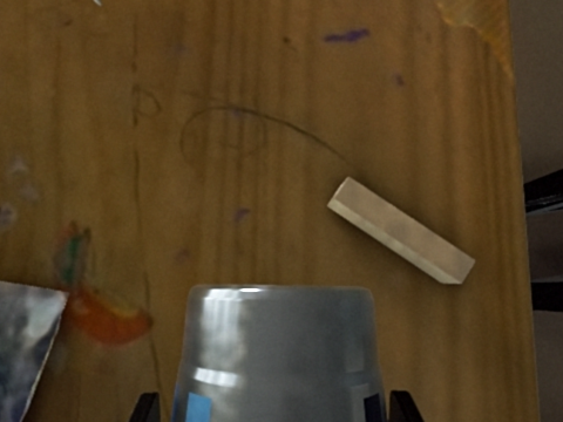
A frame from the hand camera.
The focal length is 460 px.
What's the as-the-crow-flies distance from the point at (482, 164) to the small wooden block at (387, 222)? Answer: Around 7.6 centimetres.
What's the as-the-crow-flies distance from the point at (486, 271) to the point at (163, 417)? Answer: Around 18.9 centimetres.
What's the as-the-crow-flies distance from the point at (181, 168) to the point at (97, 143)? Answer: Around 4.9 centimetres.
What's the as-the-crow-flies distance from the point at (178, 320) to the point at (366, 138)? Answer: Around 14.5 centimetres.
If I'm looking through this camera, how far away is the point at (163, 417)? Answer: Close to 23.4 centimetres.
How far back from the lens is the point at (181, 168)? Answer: The point at (181, 168) sits about 25.4 centimetres away.
